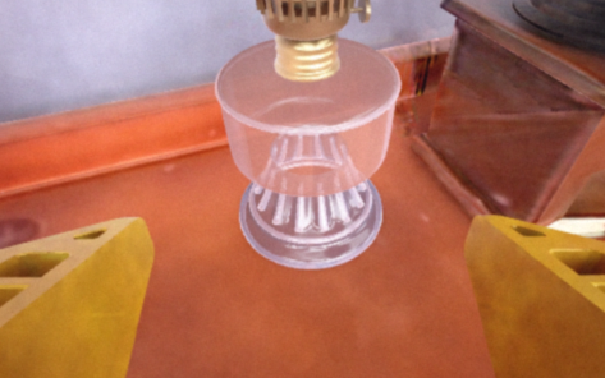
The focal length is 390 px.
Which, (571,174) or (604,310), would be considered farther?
(571,174)

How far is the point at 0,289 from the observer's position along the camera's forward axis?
66mm

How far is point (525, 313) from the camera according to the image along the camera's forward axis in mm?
76

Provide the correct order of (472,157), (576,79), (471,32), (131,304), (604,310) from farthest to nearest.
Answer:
(472,157) → (471,32) → (576,79) → (131,304) → (604,310)

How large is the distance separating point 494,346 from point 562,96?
0.10 meters

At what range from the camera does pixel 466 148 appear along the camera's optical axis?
19.2 cm

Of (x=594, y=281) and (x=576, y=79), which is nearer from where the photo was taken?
(x=594, y=281)

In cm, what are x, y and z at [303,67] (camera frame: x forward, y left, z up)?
(13.0, 0.0, 4.1)

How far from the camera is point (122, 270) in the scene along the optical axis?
0.09 m

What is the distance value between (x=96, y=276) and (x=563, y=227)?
189 mm

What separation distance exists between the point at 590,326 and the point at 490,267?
31mm

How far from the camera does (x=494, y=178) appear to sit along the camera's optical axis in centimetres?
18.0

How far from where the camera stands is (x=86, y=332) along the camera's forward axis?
0.08 metres

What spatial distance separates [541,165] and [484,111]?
3.6 cm

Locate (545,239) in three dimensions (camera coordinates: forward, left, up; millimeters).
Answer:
(80, -51, -11)

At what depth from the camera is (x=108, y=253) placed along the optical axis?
0.08 metres

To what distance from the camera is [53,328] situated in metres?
0.07

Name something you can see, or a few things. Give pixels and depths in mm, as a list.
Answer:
- clear glass oil lamp [328, 156]: 129 mm
- brass burner [305, 10]: 112 mm
